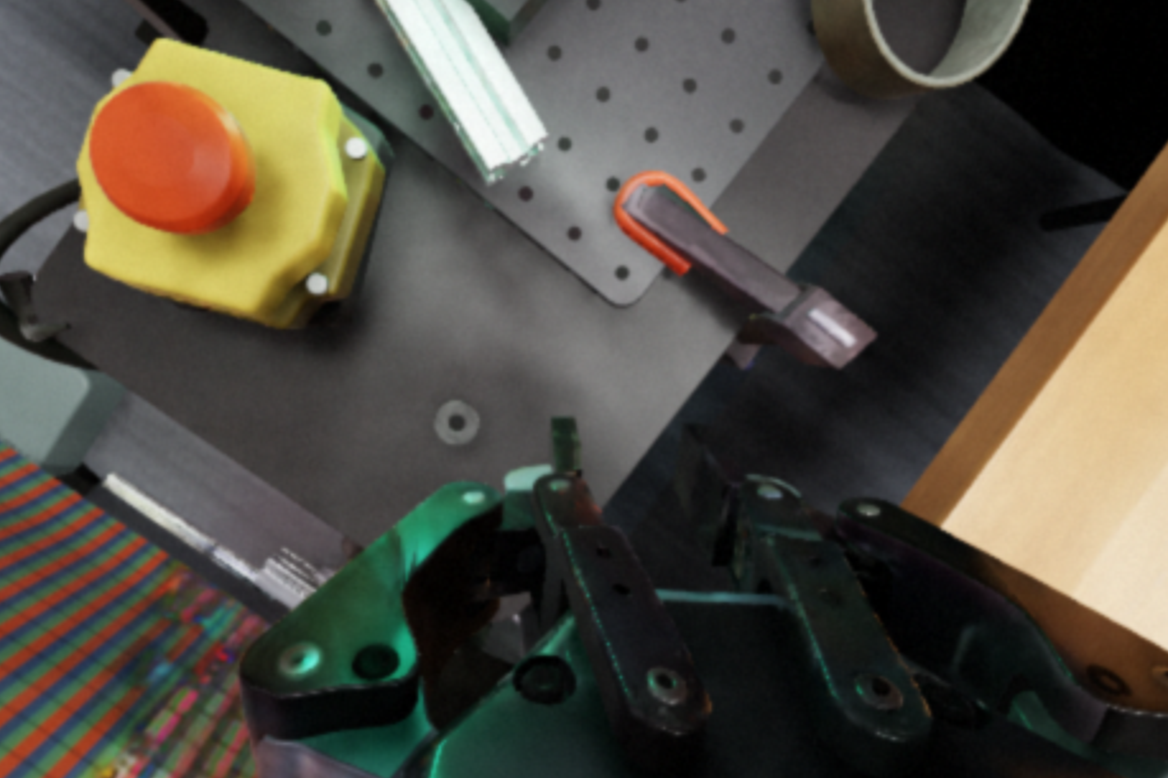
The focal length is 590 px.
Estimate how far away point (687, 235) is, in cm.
22.5
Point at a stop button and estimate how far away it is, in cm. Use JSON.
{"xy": [230, 233], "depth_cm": 18.9}
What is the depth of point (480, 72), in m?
0.217
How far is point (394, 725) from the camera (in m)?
0.078
